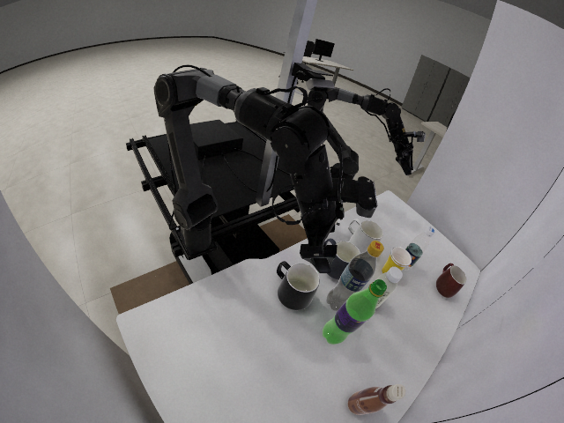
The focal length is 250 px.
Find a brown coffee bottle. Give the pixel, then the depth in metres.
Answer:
[377,400], 0.350 metres

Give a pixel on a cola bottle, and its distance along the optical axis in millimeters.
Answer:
[365, 264], 491 millimeters

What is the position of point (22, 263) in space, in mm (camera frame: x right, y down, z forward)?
(-340, 68, 197)

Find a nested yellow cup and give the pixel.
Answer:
(402, 257)

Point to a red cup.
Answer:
(448, 277)

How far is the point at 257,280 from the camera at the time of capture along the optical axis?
0.643 m

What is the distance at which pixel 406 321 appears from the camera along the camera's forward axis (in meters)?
0.621

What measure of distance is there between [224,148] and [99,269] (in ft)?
3.512

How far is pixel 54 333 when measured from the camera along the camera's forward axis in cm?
20.8

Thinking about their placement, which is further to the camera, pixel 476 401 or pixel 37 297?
pixel 476 401

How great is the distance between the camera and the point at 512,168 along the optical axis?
26.15 inches

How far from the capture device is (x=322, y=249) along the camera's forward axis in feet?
1.152

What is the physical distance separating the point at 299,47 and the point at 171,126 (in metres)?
0.364

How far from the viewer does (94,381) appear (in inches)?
9.84

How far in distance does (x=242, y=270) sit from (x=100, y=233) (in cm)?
134.3

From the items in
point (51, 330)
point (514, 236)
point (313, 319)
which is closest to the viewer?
point (51, 330)

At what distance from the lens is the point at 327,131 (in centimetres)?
31.2

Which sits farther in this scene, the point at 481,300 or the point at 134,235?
the point at 134,235

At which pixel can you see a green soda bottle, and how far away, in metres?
[355, 315], 0.433 metres

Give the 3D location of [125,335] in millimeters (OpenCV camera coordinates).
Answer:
(-355, 281, 443)

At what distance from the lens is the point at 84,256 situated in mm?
1234

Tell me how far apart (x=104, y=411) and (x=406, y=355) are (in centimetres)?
68.0

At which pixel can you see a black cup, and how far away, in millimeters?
[301, 276], 640 millimeters
